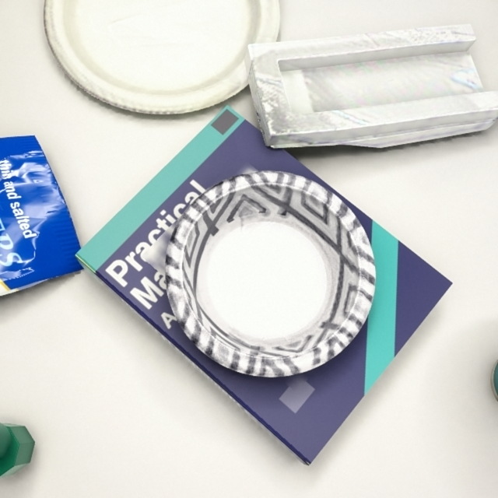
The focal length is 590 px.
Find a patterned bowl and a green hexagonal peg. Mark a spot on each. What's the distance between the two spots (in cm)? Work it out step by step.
Patterned bowl: at (257, 260), depth ≈ 46.2 cm
Green hexagonal peg: at (19, 446), depth ≈ 42.4 cm
Offset across the image ≈ 21.7 cm
Depth offset = 46.2 − 42.4 = 3.8 cm
Straight-line distance = √(offset across the image² + depth offset²) = √(21.7² + 3.8²) = 22.0 cm
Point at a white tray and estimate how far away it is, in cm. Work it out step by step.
Location: (299, 109)
Edge pixels: (366, 33), (378, 147)
Size in pixels = √((378 − 366)² + (147 − 33)²) = 115 px
Physical size ≈ 10.4 cm
Distance = focal length × physical size ÷ size in pixels = 590 × 10.4 ÷ 115 = 53.4 cm
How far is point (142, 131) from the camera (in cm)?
54.0
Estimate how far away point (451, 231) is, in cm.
53.0
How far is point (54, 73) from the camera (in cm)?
55.1
